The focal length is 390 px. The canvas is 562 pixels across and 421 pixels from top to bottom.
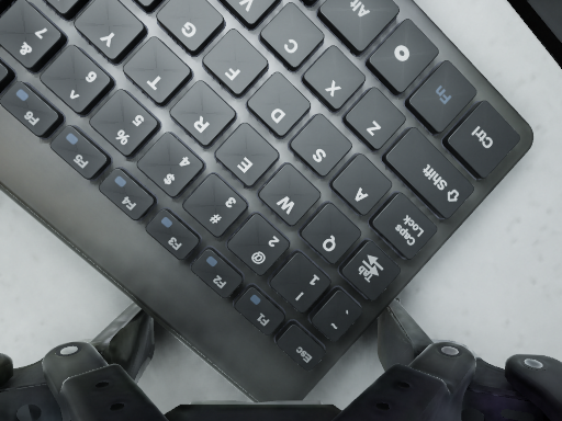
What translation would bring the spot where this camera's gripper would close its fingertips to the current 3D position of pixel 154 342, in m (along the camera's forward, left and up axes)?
(-0.011, 0.044, -0.009)

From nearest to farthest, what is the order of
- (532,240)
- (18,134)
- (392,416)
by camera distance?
(392,416)
(18,134)
(532,240)

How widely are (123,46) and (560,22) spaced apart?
0.27m

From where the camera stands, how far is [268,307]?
0.13m

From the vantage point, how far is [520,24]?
13.8 cm

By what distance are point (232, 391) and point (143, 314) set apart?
1.95 inches

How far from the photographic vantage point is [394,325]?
0.410ft

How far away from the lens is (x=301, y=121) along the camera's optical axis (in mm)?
127

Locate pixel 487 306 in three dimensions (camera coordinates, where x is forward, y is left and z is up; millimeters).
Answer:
(152, -81, -38)

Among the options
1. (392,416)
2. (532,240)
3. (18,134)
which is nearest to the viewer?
(392,416)

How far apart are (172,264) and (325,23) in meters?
0.09

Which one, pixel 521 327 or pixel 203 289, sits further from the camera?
pixel 521 327

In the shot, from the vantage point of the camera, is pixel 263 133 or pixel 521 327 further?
pixel 521 327

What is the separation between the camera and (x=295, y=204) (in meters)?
0.12

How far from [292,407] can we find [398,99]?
0.10 m

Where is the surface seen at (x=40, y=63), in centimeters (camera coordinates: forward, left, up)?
(11.5, 7.1, 4.4)

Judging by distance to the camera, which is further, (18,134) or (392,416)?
(18,134)

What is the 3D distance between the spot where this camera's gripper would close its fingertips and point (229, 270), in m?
0.04

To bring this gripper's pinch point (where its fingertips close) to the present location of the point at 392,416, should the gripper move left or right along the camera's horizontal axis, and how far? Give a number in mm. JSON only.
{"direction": "right", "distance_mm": 25}

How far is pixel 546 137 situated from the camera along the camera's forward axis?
0.14m

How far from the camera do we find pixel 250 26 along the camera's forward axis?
12.1 centimetres

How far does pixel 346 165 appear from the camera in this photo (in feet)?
0.42

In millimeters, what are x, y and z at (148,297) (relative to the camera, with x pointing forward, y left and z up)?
(125, 43, -28)

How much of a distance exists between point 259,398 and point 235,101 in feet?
0.32

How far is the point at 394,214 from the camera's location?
128 millimetres

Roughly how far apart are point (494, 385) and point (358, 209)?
0.196ft
